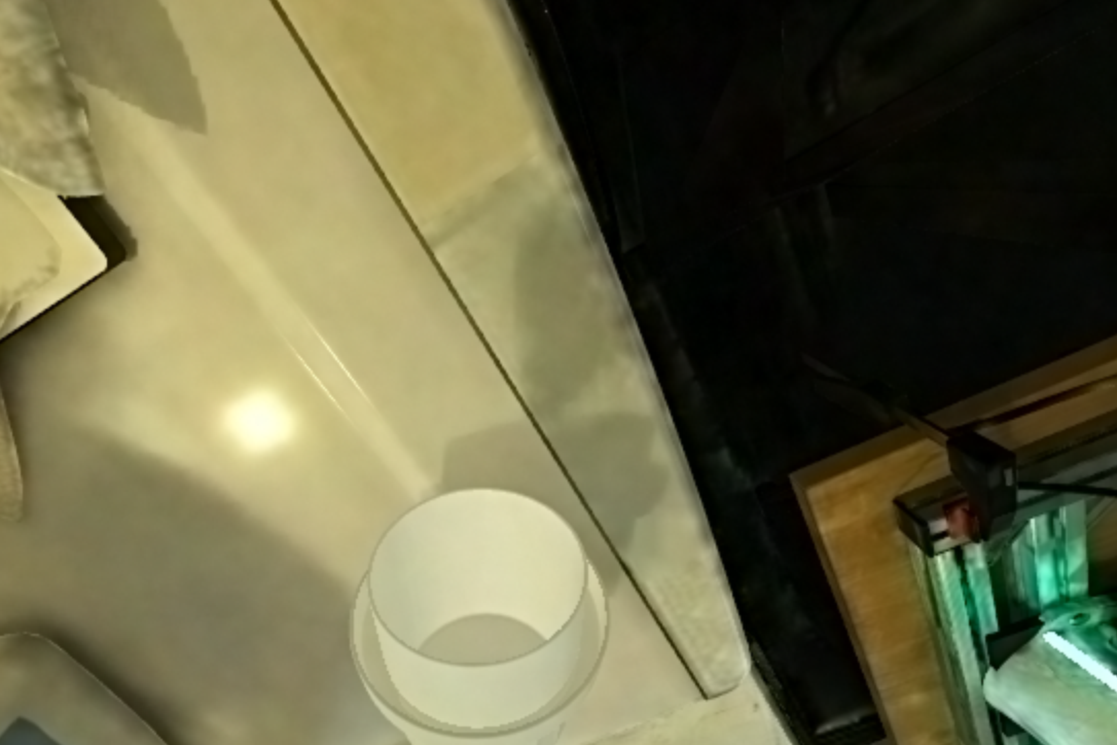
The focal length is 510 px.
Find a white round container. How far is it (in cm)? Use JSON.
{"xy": [507, 639], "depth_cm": 18.4}
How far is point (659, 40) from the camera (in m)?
0.864
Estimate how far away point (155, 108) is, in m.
0.122
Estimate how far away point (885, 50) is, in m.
0.954
